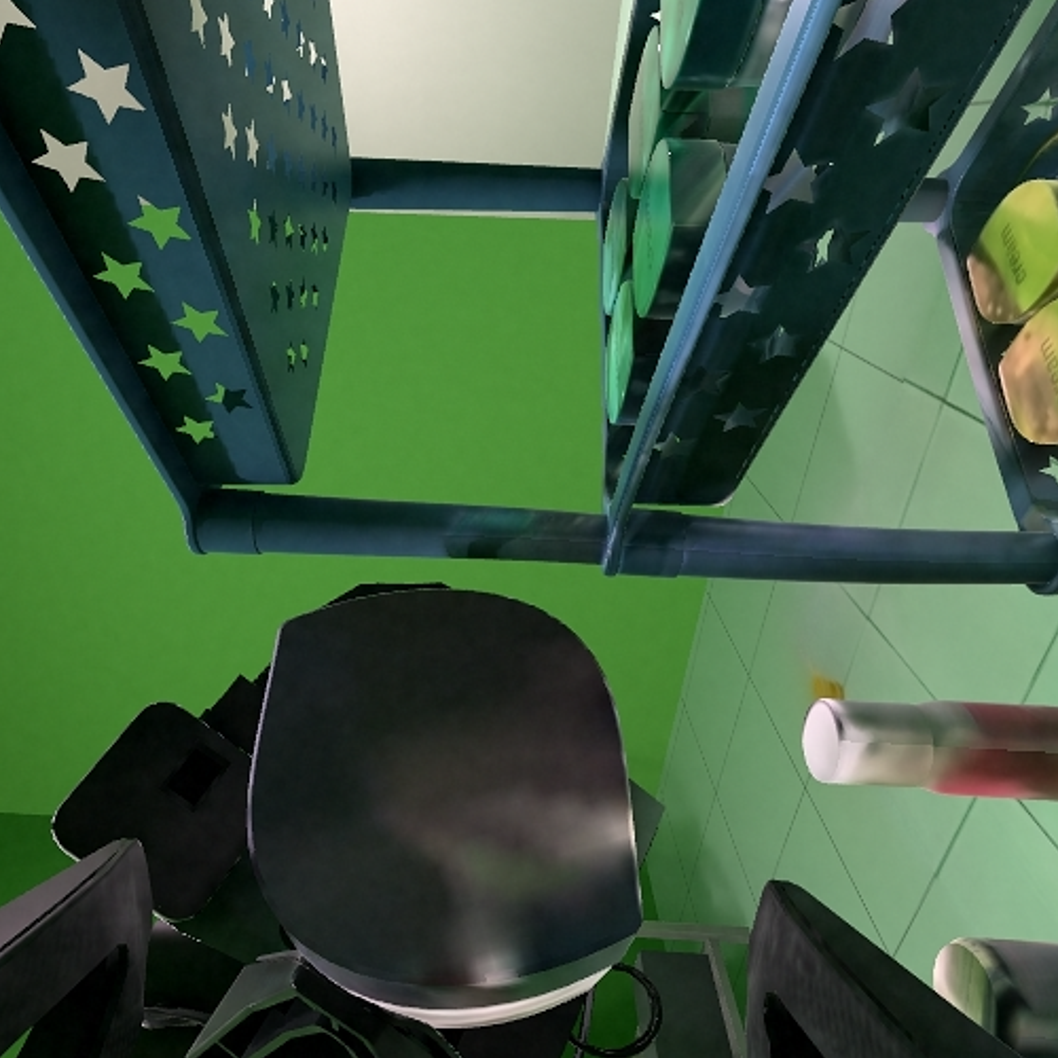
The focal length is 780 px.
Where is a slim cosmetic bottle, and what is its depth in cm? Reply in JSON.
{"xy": [1048, 764], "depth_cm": 23.4}
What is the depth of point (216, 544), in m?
0.27
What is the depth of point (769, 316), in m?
0.18
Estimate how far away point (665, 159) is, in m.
0.21
